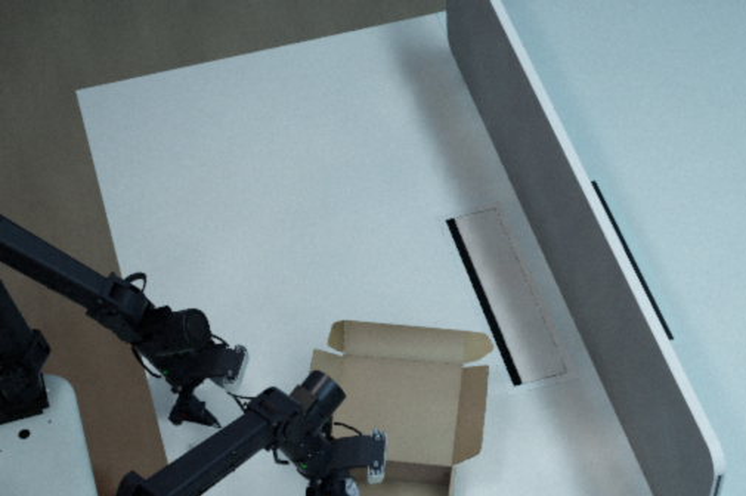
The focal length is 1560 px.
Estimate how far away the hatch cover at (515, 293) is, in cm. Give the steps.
Real size: about 7.6 cm
Edge pixels: (490, 304), (530, 287)
Size in pixels = sqrt((530 - 490)^2 + (304 - 287)^2) = 43 px
Distance = focal length * real size / size in pixels = 1560 * 7.6 / 43 = 275.7 cm
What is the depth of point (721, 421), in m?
2.490
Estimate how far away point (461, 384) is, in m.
2.431
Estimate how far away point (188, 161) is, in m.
2.810
